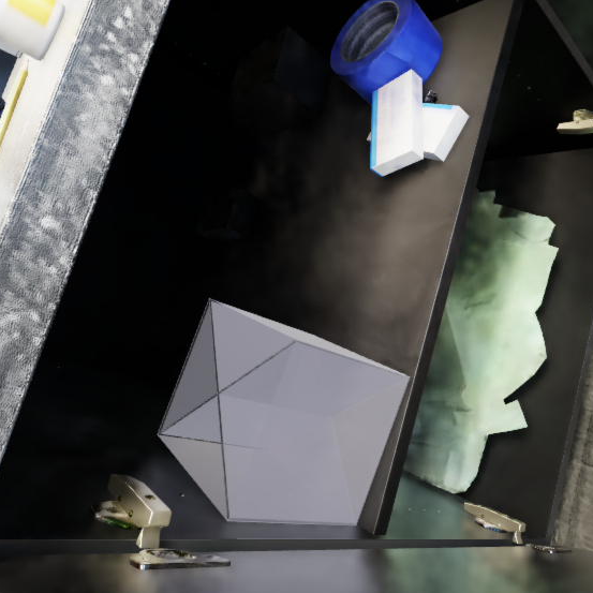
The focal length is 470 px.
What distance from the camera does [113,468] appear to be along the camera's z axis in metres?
0.397

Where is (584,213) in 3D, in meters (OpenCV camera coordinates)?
(0.444, -0.130, 0.766)

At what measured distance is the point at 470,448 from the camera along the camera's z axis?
744 mm

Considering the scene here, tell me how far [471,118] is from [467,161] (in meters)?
0.051

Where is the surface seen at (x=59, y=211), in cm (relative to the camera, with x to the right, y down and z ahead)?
(-11.2, -4.0, 21.1)

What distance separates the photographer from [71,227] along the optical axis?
0.707 ft

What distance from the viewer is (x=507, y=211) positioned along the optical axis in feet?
2.692

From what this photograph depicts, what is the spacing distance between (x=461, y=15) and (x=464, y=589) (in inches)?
22.80

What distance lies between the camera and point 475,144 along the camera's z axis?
0.496 metres

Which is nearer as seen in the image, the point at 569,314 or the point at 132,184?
the point at 569,314

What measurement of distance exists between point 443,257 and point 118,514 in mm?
367

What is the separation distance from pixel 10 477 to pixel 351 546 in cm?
28.5

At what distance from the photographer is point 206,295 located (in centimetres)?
80.2

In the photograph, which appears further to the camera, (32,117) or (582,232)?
(582,232)

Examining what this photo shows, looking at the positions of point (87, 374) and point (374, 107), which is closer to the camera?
point (374, 107)

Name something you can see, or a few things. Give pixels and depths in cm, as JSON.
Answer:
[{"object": "white box", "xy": [454, 118], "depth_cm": 50.0}, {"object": "blue tape roll", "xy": [389, 19], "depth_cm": 58.3}, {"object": "yellow pencil", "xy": [21, 75], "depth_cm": 36.4}, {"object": "grey faceted box", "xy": [273, 424], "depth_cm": 37.9}, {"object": "dark box", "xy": [267, 87], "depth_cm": 66.1}, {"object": "white bottle", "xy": [20, 5], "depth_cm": 26.4}]

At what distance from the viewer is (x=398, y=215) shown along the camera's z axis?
0.543 m

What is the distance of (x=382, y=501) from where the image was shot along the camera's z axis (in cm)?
45.8
